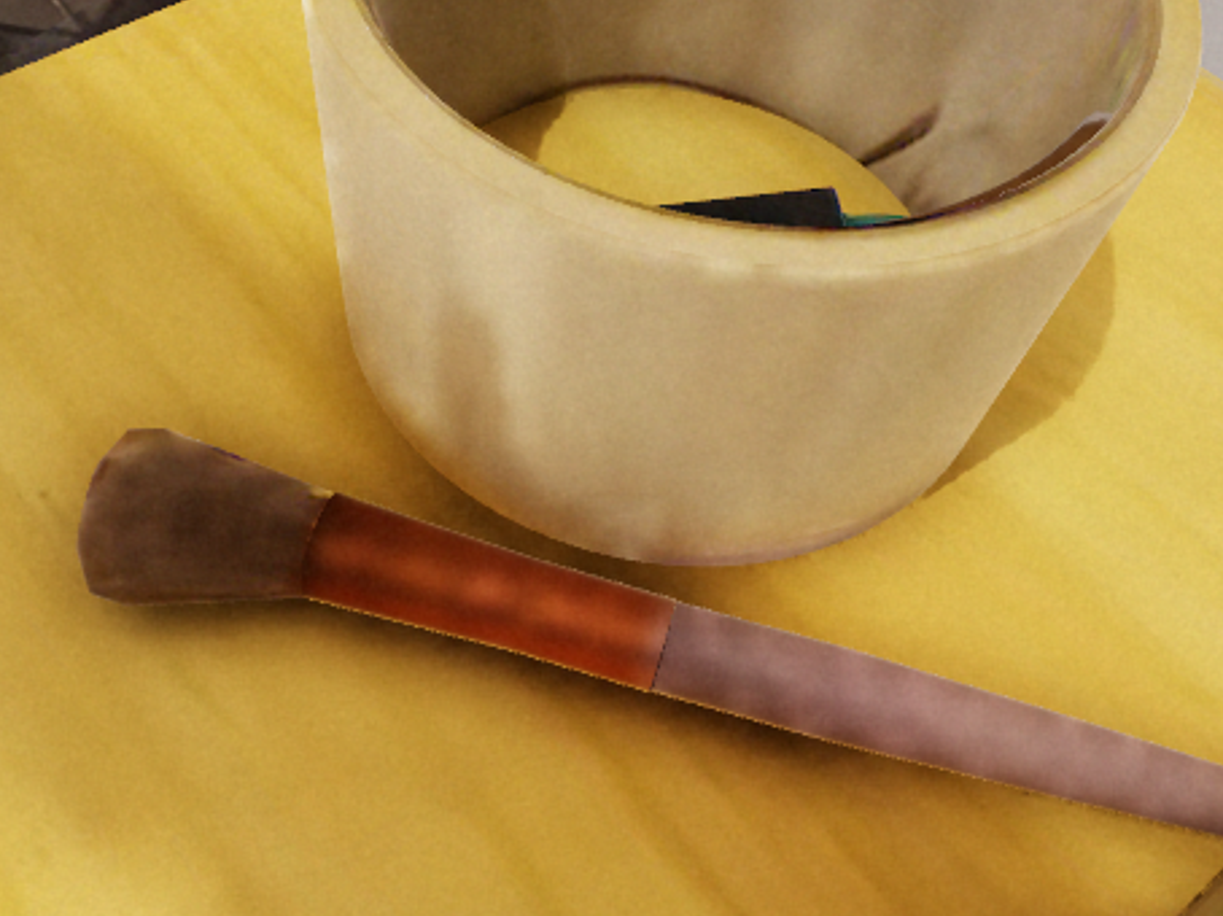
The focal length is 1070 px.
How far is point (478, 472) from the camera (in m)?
0.125
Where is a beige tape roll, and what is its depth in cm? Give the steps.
Pixel: (782, 429)
Opposite edges: (340, 262), (1084, 262)
Size in pixels = 1084 - 340 = 744 px
Actual size ≈ 7.3 cm
Depth = focal length · actual size / size in pixels = 1070 · 7.3 / 744 = 10.5 cm
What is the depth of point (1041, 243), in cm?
8.9
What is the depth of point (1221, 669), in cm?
12.3
